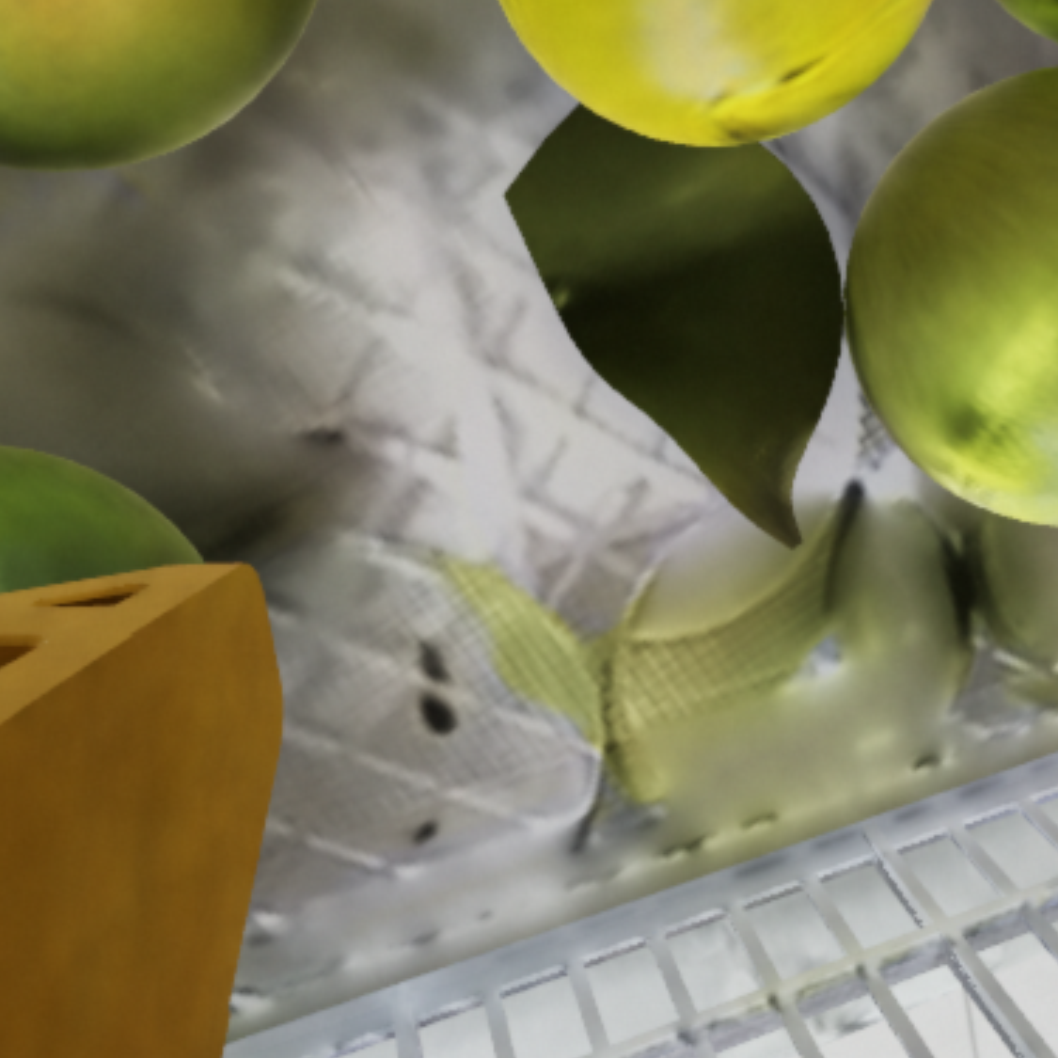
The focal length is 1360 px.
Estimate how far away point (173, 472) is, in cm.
18.4
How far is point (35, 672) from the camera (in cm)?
6.5
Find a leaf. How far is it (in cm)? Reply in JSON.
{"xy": [695, 320], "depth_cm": 20.0}
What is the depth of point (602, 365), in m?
0.195
